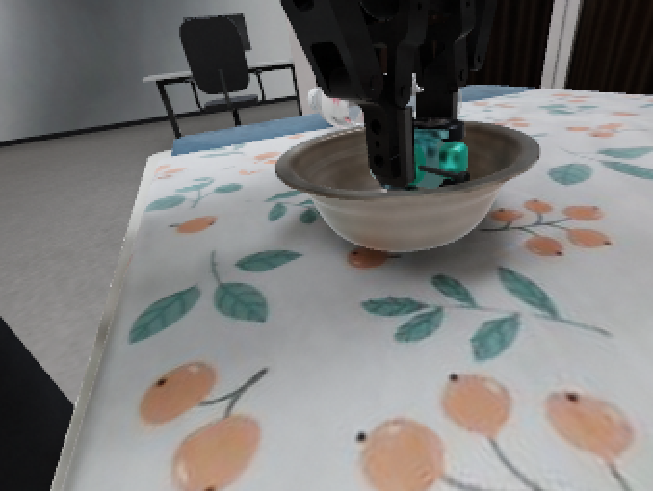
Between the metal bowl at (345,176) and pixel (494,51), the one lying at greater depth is pixel (494,51).
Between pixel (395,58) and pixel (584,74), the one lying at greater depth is pixel (584,74).
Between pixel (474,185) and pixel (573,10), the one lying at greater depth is pixel (573,10).
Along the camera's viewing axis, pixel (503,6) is 64 cm out.
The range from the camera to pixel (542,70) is 64 cm.
